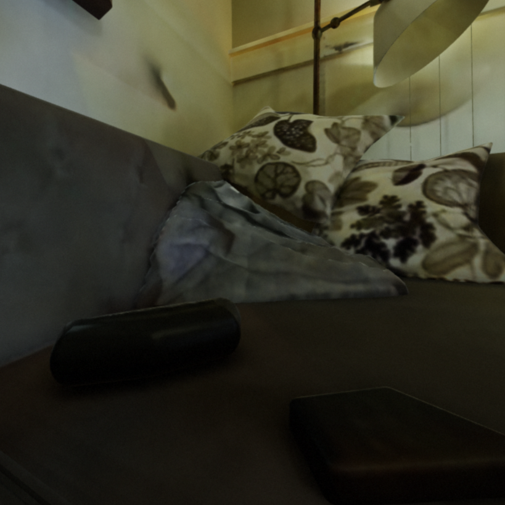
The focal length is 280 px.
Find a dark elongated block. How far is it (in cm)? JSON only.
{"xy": [164, 349], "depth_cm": 18.8}
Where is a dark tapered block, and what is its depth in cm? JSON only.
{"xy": [341, 455], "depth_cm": 11.3}
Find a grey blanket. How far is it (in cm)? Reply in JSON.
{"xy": [250, 264], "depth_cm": 43.8}
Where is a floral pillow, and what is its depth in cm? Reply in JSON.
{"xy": [409, 205], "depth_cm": 57.6}
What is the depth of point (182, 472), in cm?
12.4
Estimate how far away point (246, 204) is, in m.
0.642
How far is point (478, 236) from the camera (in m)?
0.511
